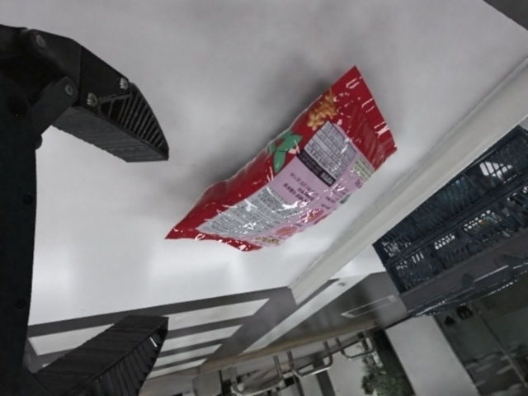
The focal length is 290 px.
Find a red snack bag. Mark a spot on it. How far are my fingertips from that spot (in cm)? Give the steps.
Where the fingertips would meet: at (166, 235), depth ~ 19.5 cm
Red snack bag: at (289, 195), depth ~ 26.6 cm
Forward = object depth - fingertip depth = 26.6 - 19.5 = 7.1 cm
Right of the fingertips ~ 8.9 cm
Down from the fingertips ~ -2.8 cm
Total distance = sqrt(forward**2 + right**2 + down**2) = sqrt(7.1**2 + 8.9**2 + (-2.8)**2) = 11.7 cm
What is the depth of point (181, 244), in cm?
41.0
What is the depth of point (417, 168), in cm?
42.7
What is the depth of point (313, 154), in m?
0.247
